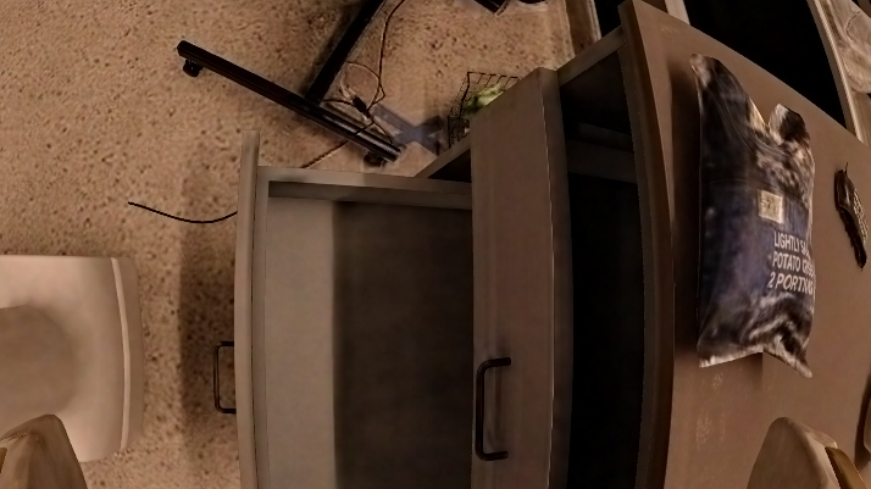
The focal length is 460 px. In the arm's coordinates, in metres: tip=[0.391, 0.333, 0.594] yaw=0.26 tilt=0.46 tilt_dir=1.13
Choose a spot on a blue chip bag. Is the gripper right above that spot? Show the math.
Blue chip bag: at (777, 170)
Spot straight below the gripper: (288, 325)
Error right in the image: about 0.227 m
Error up in the image: about 0.104 m
Image right, in the arm's axes = (cos(yaw), sin(yaw)) = (cos(0.26), sin(0.26)) = (0.966, 0.257)
Image up, in the arm's axes = (-sin(yaw), cos(yaw)) = (-0.257, 0.966)
Move = error right * image right + error up * image up = 0.227 * (0.966, 0.257) + 0.104 * (-0.257, 0.966) = (0.193, 0.159) m
Goal = tip + move = (0.391, 0.333) + (0.193, 0.159) = (0.584, 0.492) m
Length of the move = sqrt(0.193^2 + 0.159^2) = 0.250 m
Lined up (within 0.02 m)? 0.250 >= 0.02, so no
